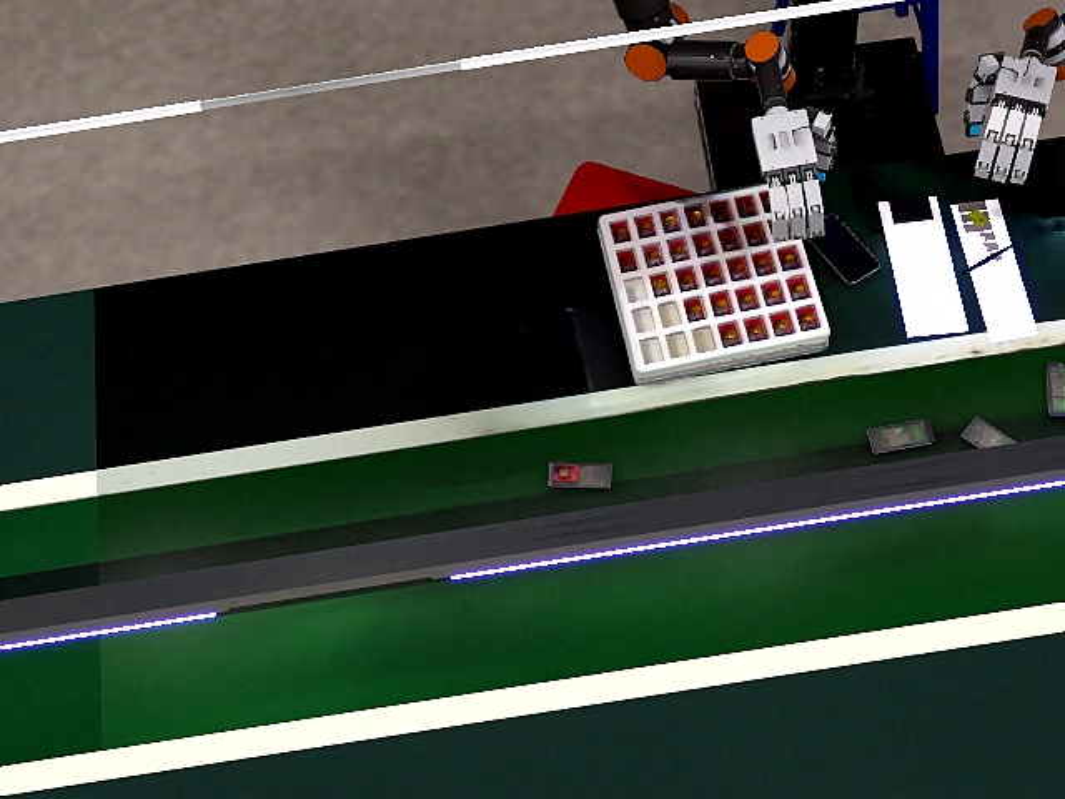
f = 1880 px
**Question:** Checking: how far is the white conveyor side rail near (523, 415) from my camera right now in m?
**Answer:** 3.5 m

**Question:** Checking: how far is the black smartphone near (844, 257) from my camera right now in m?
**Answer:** 3.6 m

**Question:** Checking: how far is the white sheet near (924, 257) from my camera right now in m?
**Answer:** 3.6 m

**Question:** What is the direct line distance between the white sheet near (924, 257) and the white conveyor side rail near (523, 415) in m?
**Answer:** 0.8 m

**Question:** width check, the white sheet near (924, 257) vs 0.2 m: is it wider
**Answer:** no

